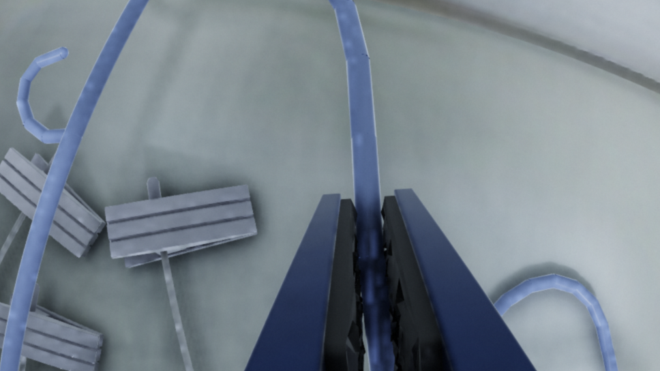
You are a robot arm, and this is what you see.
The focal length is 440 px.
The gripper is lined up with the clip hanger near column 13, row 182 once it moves 143 mm left and 6 mm up.
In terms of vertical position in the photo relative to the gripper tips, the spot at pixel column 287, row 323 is further down.
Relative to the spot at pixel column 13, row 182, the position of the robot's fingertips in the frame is lower.
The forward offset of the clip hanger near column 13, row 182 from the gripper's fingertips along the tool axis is 57 mm.
